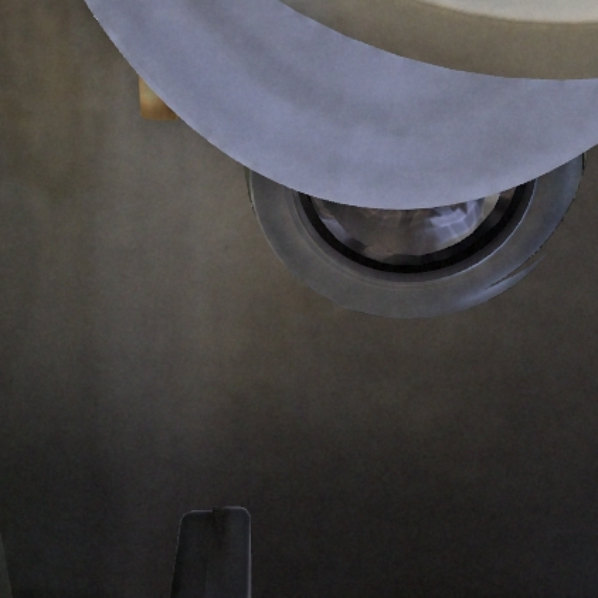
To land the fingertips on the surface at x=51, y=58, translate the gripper 5.9 cm left, 6.6 cm up and 12.7 cm forward.
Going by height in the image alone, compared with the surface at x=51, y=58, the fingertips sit lower.
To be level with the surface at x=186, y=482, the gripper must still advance 12.4 cm.
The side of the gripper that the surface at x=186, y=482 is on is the left.
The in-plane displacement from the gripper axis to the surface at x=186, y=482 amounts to 2.6 cm left and 11.7 cm down.
